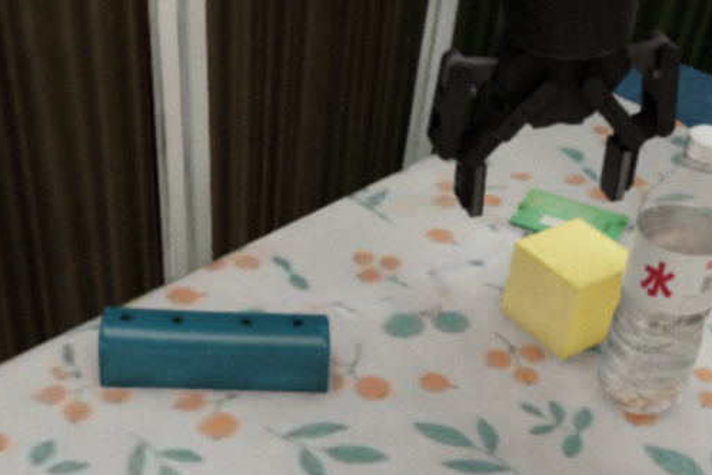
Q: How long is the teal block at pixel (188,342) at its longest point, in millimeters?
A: 165
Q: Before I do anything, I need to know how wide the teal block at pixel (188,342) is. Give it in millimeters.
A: 56
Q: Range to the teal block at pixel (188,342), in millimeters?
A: 809
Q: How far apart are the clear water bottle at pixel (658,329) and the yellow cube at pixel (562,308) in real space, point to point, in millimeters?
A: 94
